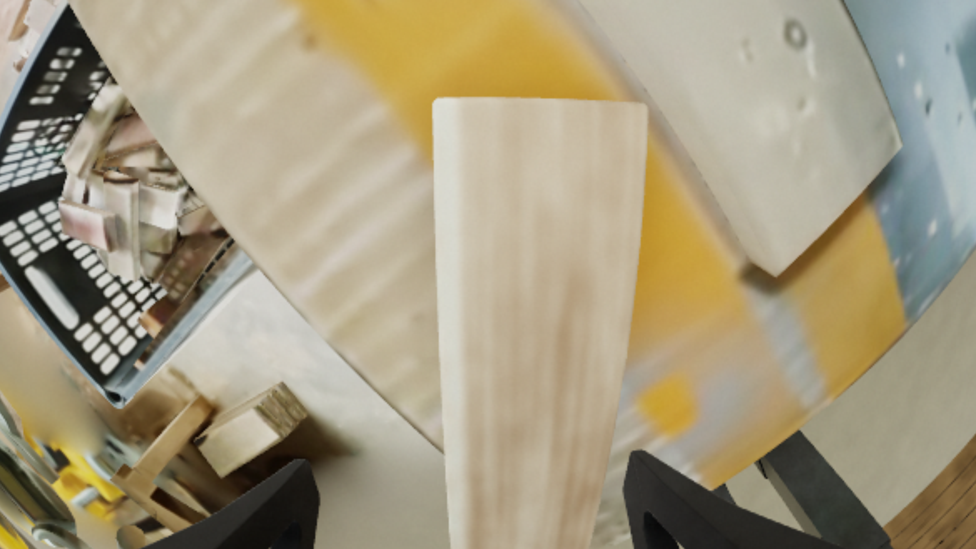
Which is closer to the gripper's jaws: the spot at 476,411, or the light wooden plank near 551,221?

The spot at 476,411

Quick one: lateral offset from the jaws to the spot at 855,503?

Right 32.3cm

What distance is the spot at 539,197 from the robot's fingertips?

Approx. 6.6cm

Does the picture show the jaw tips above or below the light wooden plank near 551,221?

Below

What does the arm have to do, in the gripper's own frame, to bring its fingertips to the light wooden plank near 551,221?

Right 1.9cm, up 5.5cm, forward 2.3cm

